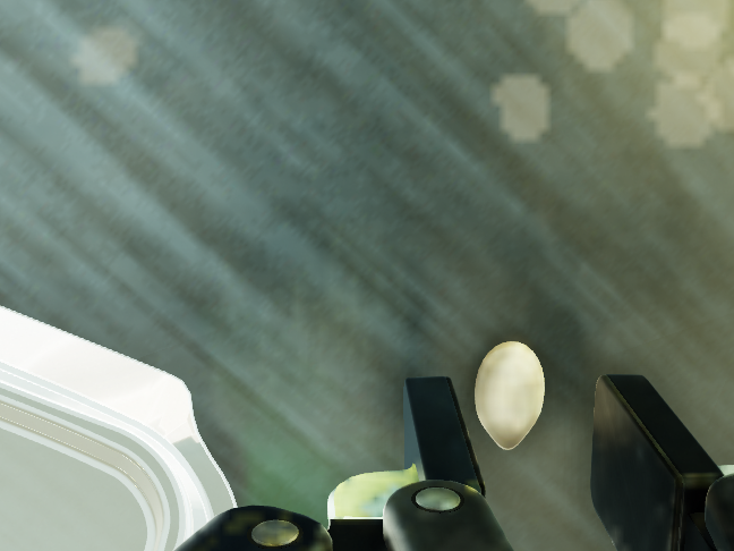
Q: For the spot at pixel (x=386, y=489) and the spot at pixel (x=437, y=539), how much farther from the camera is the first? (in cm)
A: 2.2
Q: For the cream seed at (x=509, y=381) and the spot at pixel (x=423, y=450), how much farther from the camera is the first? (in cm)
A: 3.8
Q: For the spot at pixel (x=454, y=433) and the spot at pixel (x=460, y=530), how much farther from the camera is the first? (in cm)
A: 2.9
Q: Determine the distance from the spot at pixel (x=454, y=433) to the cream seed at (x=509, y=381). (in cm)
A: 3.5
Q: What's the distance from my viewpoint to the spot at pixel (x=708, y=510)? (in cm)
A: 12.4
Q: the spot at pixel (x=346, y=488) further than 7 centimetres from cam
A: yes
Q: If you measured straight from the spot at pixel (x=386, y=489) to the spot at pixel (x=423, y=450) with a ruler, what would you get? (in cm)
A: 0.8
